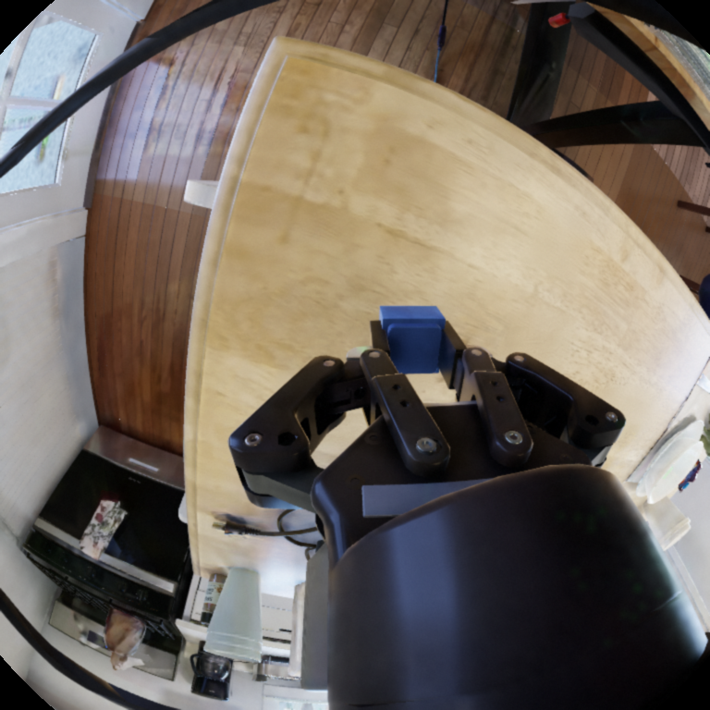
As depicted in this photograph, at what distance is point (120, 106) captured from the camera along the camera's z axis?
2.390 ft

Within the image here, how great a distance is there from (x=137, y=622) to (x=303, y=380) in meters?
1.56

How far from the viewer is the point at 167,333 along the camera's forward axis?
1209 mm

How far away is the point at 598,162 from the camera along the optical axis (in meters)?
0.87

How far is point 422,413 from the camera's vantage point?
0.09m

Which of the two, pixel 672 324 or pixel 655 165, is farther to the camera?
pixel 655 165

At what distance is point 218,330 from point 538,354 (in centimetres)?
26.1

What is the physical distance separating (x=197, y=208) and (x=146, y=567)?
1462 mm

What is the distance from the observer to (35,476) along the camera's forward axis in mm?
879

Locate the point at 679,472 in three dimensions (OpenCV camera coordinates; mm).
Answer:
(576, 210, 331)

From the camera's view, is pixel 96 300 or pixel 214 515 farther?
pixel 96 300

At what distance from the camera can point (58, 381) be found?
1038mm

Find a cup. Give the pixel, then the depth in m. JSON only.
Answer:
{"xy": [239, 641], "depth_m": 0.309}

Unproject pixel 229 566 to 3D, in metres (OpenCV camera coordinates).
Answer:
(-0.214, 0.360, 0.435)

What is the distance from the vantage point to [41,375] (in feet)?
2.95

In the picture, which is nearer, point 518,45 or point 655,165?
point 518,45

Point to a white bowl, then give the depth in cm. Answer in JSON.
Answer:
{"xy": [677, 451], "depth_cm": 29.0}

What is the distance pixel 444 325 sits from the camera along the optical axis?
6.15 inches

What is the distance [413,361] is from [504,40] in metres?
1.35
